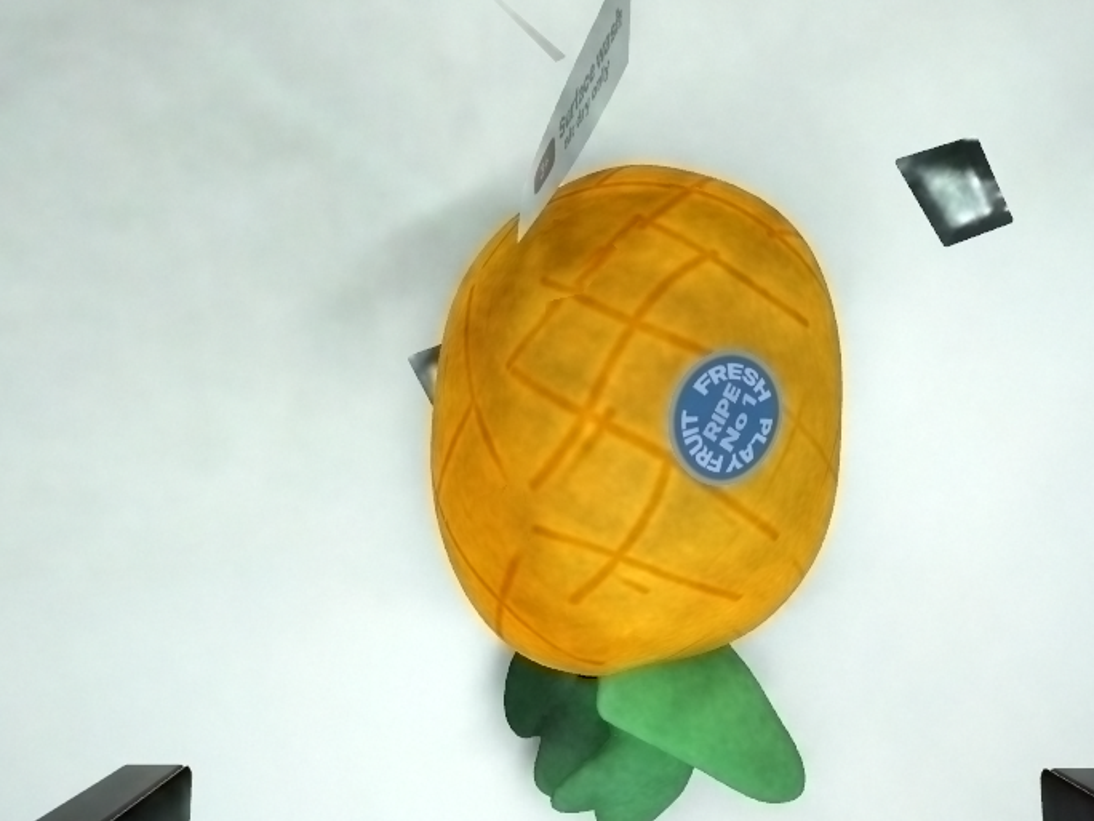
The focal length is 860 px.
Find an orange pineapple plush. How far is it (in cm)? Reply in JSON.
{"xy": [632, 399], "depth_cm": 13.5}
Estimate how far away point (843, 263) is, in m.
0.220
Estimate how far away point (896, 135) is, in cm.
22.2
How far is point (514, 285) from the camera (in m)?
0.148
